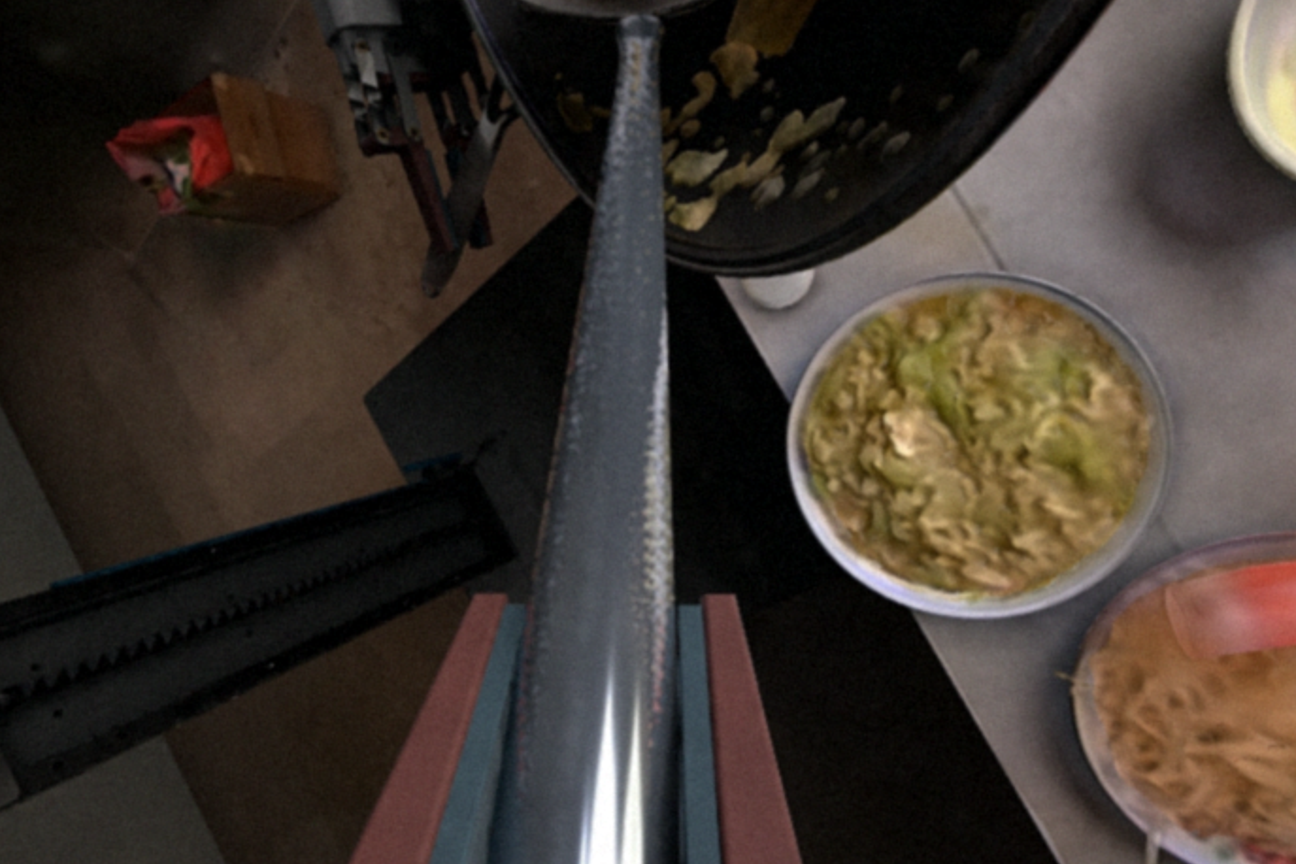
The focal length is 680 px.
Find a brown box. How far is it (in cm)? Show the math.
Pixel: (270, 183)
Endpoints: (229, 74), (264, 226)
Size in the image = sqrt((264 - 229)^2 + (226 - 74)^2) = 156 px
Real size ≈ 34.5 cm
Distance from the camera = focal length * real size / size in the image = 680 * 34.5 / 156 = 150.4 cm
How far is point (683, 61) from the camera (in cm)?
31.6
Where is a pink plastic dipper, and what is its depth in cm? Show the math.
Pixel: (1289, 593)
Endpoints: (1273, 564), (1285, 646)
Size in the image = sqrt((1285 - 1273)^2 + (646 - 564)^2) = 83 px
Real size ≈ 3.1 cm
Distance from the camera = focal length * real size / size in the image = 680 * 3.1 / 83 = 25.4 cm
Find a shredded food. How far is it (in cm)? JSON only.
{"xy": [1249, 712], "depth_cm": 31.6}
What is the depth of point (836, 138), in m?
0.251
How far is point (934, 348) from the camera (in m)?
0.357
